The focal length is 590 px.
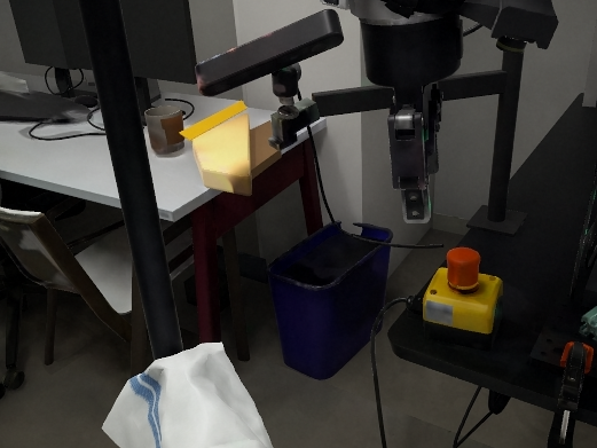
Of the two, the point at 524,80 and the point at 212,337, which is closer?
the point at 212,337

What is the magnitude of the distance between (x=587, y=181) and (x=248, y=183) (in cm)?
69.3

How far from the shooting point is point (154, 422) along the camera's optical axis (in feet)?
1.626

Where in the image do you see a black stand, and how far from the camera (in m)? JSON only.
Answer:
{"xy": [119, 108], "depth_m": 0.420}

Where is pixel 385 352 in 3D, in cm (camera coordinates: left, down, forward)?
(-28.8, 42.4, 196.0)

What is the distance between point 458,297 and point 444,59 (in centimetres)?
32.3

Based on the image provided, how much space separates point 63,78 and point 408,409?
5.471 feet

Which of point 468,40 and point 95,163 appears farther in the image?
point 468,40

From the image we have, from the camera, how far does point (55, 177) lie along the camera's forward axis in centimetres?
159.7

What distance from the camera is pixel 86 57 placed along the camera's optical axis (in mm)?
1950

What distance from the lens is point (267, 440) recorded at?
1.641ft

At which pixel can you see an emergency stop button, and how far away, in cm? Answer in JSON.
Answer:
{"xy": [468, 270], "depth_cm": 66.5}

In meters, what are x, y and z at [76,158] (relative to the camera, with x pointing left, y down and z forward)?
(0.642, -0.189, 1.708)

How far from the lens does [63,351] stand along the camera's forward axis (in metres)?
2.050

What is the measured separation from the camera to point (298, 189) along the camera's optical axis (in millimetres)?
2076

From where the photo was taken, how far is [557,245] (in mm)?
877

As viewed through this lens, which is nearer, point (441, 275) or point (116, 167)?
point (116, 167)

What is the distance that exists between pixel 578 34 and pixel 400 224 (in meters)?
0.902

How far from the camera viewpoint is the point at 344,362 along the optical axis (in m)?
1.906
